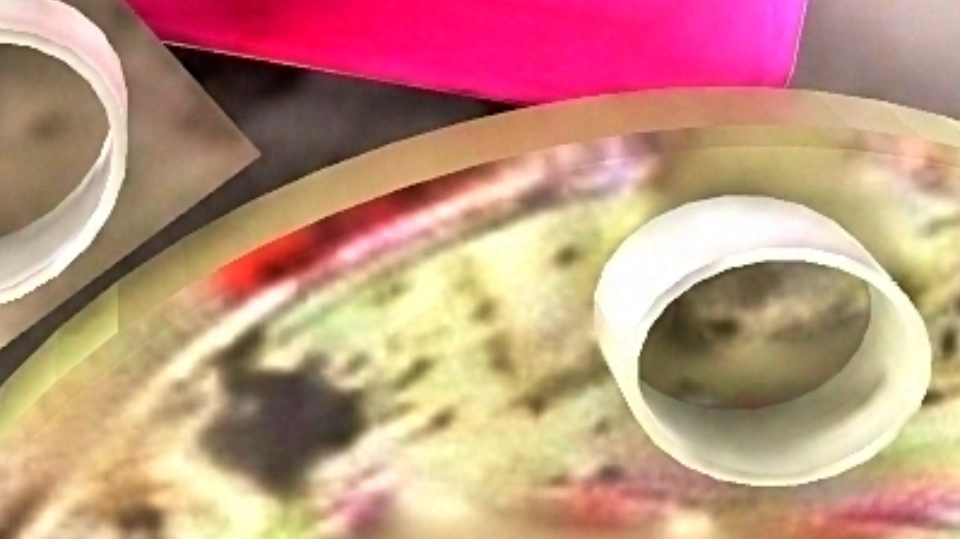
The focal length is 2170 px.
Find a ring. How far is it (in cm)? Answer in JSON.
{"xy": [768, 441], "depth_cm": 24.6}
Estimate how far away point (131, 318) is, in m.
0.23
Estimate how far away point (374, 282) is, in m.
0.24
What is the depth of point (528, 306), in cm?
24.2
